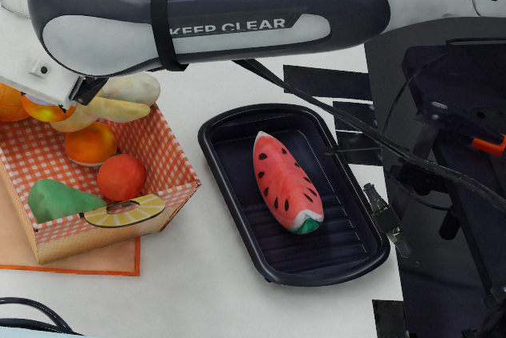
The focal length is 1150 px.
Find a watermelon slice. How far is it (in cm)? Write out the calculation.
Location: (304, 201)
Edge pixels: (262, 196), (303, 170)
Size in pixels = √((303 - 262)² + (196 - 170)²) = 49 px
Real size ≈ 5.2 cm
Depth = focal length · real size / size in pixels = 1150 · 5.2 / 49 = 122.0 cm
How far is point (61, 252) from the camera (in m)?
1.177
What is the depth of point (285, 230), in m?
1.245
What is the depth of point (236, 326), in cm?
116.8
